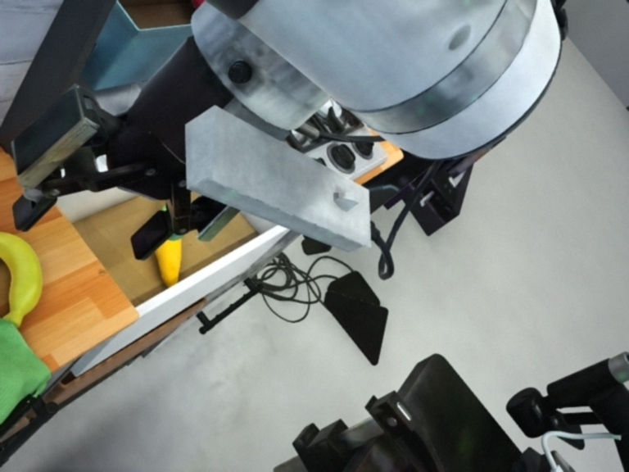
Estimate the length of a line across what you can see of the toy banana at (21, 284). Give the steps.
Actual span ≈ 7.7 cm
Endpoints: (20, 237), (23, 317)
Apparent span = √((23 − 20)² + (317 − 237)²) = 80 px
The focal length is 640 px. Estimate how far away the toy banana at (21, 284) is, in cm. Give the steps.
Distance from the camera = focal length × actual span / apparent span = 640 × 7.7 / 80 = 61.6 cm
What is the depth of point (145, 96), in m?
0.369
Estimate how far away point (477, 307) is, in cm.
224.8
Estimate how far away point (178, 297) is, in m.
0.758
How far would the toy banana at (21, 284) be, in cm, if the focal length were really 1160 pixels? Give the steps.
Distance from the camera = focal length × actual span / apparent span = 1160 × 7.7 / 80 = 111.7 cm
